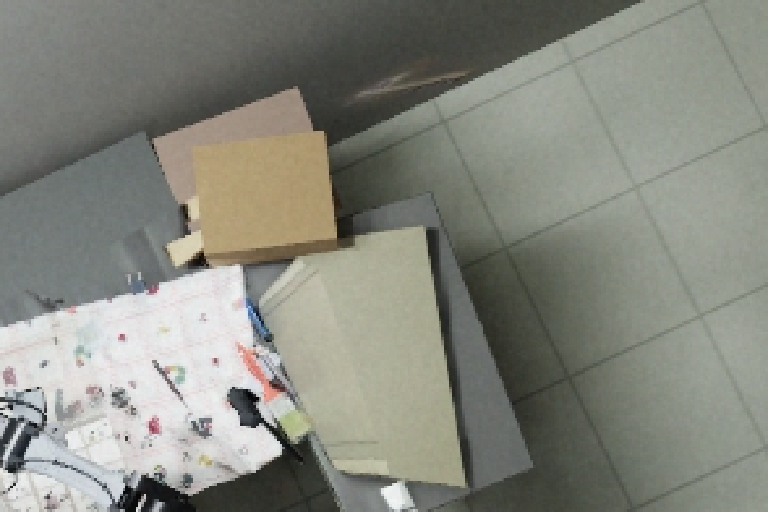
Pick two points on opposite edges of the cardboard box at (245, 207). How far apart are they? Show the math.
Actual size: about 21.5 cm
Edges: (237, 141), (252, 263)
Size in the image = sqrt((252 - 237)^2 + (263 - 141)^2) = 123 px
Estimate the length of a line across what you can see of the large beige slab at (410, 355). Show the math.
Actual size: about 35.1 cm
Edges: (298, 399), (482, 328)
Size in the image = sqrt((482 - 298)^2 + (399 - 328)^2) = 197 px
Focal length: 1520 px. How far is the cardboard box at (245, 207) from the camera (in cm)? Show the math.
Depth = focal length * actual size / size in the image = 1520 * 21.5 / 123 = 265.7 cm
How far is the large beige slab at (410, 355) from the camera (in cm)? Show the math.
Depth = focal length * actual size / size in the image = 1520 * 35.1 / 197 = 270.8 cm
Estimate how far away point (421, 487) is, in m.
2.671
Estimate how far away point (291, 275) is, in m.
2.705
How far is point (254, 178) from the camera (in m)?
2.601
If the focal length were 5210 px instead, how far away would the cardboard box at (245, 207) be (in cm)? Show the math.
Depth = focal length * actual size / size in the image = 5210 * 21.5 / 123 = 910.7 cm
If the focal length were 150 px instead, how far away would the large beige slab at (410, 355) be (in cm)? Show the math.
Depth = focal length * actual size / size in the image = 150 * 35.1 / 197 = 26.7 cm
